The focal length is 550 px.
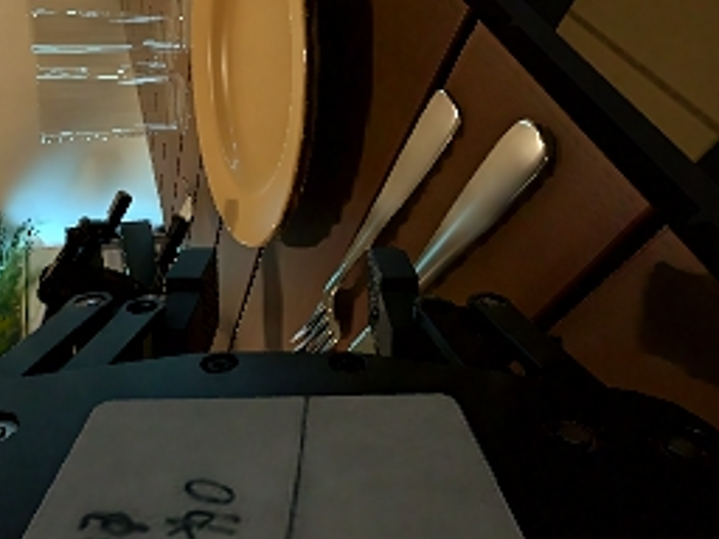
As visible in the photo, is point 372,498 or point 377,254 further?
point 377,254

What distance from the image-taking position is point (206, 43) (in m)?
0.378

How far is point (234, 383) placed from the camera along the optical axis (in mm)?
67

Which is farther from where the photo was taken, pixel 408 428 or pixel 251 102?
pixel 251 102

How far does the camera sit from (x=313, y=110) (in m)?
0.234

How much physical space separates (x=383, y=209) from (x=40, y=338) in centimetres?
16.1

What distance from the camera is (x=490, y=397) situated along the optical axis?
0.221 feet

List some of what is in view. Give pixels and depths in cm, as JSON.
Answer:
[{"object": "clear glass", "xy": [54, 15], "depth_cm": 43.0}, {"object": "silver knife", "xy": [470, 223], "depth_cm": 18.5}, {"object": "silver fork", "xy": [428, 138], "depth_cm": 19.7}, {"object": "yellow plate", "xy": [242, 29], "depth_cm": 34.1}]

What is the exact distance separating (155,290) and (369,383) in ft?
1.084

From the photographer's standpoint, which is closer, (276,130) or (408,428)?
(408,428)

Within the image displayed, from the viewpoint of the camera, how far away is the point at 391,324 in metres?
0.098

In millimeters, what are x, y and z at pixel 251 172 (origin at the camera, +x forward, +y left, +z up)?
(356, 75, 68)

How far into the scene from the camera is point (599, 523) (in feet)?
0.170

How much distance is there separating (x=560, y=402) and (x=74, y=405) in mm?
54

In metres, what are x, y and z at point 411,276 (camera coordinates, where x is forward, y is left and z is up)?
(0.110, -0.009, 0.000)

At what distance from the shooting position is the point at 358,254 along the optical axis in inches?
9.76

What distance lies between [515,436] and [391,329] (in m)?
0.038

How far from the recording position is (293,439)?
0.191 ft
